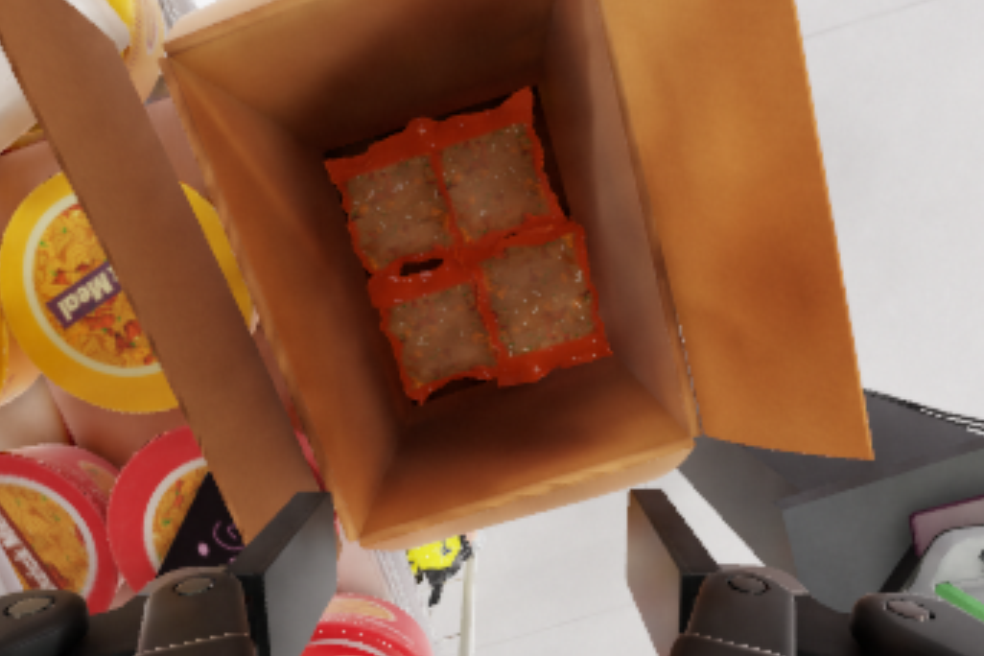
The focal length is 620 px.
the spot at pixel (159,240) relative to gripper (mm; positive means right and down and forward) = [-146, -72, 152]
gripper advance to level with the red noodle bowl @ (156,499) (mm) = 280
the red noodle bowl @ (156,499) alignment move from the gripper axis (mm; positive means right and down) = [-231, 94]
